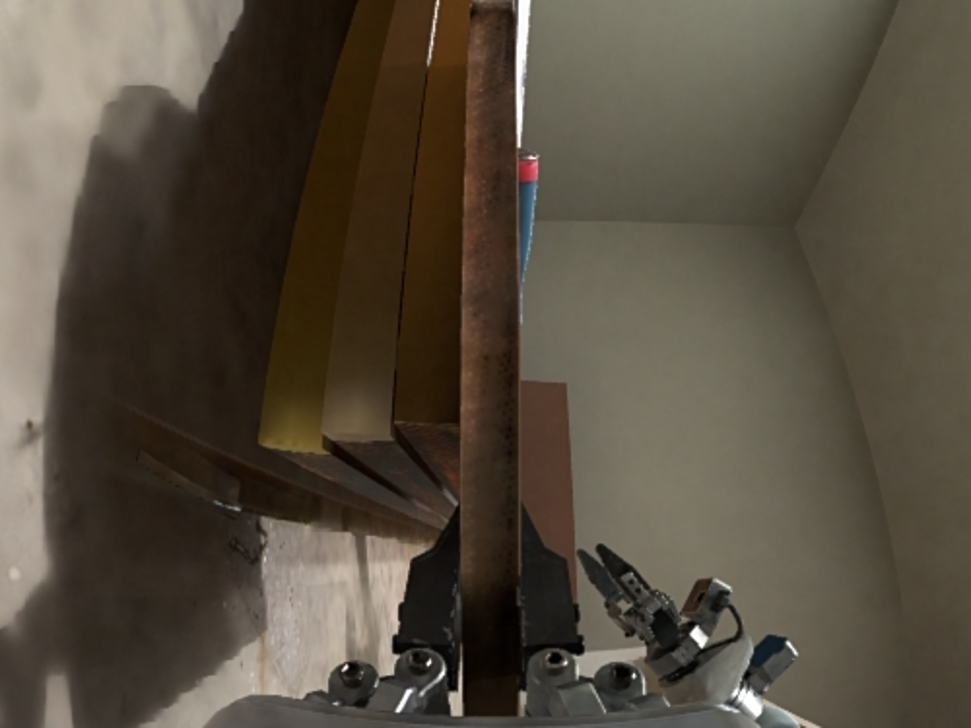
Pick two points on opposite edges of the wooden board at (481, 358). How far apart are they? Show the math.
Real span: about 1.4 cm
Opposite edges: (460, 358), (520, 358)
Span in the image = 520 - 460 = 60 px
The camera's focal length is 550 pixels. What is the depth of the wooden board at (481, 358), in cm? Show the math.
Distance from the camera = focal length * real span / span in the image = 550 * 1.4 / 60 = 12.8 cm
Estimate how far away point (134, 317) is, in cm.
18.4
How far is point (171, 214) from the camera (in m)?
0.211
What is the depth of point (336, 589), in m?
0.425
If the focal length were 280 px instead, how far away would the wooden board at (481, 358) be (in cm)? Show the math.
Distance from the camera = focal length * real span / span in the image = 280 * 1.4 / 60 = 6.5 cm
